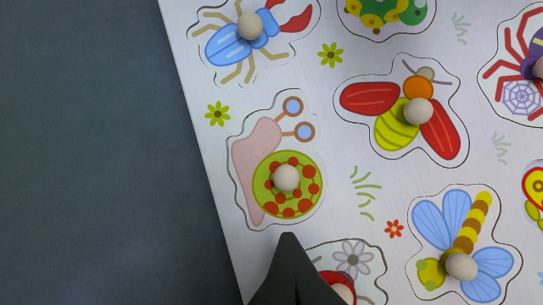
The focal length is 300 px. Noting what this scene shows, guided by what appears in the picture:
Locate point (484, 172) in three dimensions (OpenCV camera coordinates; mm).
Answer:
(106, 10, 148)

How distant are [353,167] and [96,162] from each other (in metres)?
0.134

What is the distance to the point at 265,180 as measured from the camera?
0.149m

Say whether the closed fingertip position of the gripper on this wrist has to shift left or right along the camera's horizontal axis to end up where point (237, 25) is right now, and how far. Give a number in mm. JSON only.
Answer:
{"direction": "left", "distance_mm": 22}

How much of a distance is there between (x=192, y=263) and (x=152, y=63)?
108 mm

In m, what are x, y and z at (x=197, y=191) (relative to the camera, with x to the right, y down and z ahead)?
(-0.039, 0.021, 0.157)

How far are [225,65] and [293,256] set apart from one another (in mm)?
101

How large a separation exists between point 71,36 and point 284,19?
11.5 centimetres

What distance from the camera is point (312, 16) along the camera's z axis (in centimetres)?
15.3

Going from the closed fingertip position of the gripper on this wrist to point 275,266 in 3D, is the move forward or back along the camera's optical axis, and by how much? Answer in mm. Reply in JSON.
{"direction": "back", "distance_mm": 31}

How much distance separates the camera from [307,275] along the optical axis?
8.3 centimetres

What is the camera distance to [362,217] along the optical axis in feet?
0.486

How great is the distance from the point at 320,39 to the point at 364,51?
2.3cm

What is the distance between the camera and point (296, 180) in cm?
13.8

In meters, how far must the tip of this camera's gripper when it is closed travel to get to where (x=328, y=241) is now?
0.039

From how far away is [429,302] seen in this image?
0.146m

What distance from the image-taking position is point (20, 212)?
0.158m

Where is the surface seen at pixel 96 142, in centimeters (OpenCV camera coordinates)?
(-9.3, -0.5, 15.9)

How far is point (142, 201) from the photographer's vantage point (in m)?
0.157

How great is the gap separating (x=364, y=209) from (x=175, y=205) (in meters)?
0.097

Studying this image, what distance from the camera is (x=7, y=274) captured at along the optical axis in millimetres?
156

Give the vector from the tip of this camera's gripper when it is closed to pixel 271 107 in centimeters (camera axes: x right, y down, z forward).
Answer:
(-0.6, -5.9, 3.3)
